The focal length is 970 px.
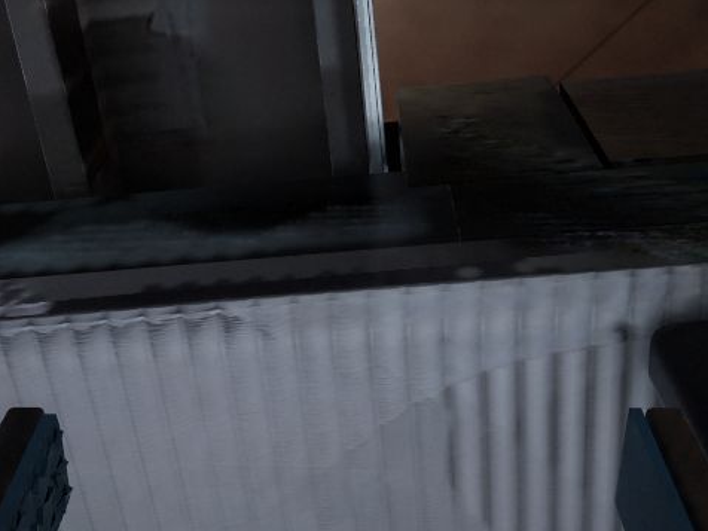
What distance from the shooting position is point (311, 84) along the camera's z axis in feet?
1.294

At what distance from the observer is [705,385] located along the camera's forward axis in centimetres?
24.7

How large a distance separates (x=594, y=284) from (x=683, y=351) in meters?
0.030

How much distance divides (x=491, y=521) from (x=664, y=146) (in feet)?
0.470

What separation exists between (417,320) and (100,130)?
174 mm

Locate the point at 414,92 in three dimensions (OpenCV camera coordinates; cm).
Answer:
(2.6, -7.5, 42.5)

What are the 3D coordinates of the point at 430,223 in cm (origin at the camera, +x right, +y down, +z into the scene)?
(2.4, -1.3, 31.0)

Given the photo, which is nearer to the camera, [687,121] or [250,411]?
[250,411]

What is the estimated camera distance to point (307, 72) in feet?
1.286

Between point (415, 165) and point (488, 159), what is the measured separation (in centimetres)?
2.6

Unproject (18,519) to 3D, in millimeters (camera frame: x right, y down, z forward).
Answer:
(-49, 37, 143)

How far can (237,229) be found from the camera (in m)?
0.319

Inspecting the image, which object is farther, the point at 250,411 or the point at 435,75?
the point at 435,75

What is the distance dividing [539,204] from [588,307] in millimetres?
50

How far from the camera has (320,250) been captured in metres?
0.300

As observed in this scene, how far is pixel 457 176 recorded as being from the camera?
1.114 ft

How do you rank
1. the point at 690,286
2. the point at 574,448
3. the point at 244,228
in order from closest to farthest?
the point at 690,286 < the point at 574,448 < the point at 244,228

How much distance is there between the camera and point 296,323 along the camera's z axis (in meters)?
0.278

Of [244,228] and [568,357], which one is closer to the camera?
[568,357]

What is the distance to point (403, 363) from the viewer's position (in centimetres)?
28.4

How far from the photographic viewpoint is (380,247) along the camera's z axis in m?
0.298

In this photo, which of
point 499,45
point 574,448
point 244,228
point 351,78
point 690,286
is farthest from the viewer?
point 499,45

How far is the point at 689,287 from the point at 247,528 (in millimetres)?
156
